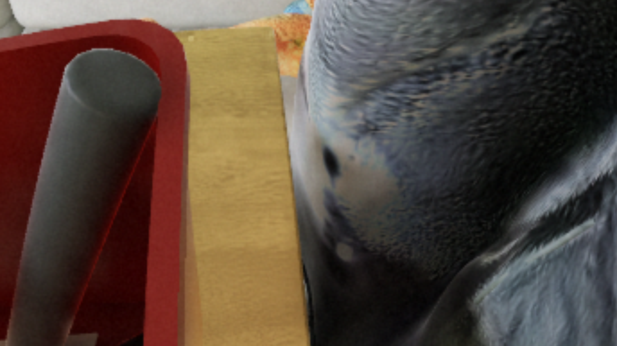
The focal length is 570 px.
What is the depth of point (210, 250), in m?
0.23
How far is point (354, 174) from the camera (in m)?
0.28
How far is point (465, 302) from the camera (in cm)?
23.9
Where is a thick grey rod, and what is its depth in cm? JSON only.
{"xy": [79, 196], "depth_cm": 9.1}
